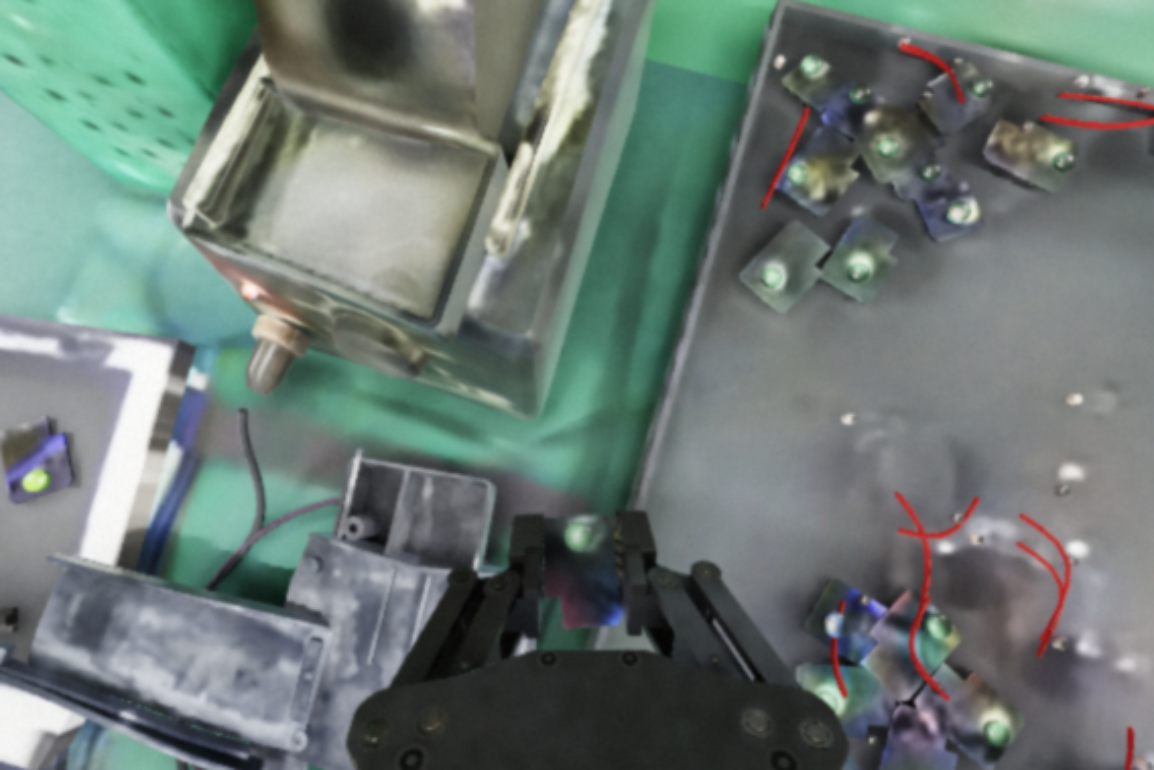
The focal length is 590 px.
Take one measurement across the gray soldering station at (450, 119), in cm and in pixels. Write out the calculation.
Actual size ≈ 12.1 cm
Edges: (225, 80), (621, 150)
Size in the image = sqrt((621 - 225)^2 + (150 - 80)^2) = 402 px
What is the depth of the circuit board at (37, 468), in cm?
23.9
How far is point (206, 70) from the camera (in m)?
0.173
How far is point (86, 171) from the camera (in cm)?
26.7
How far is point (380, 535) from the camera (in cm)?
23.0
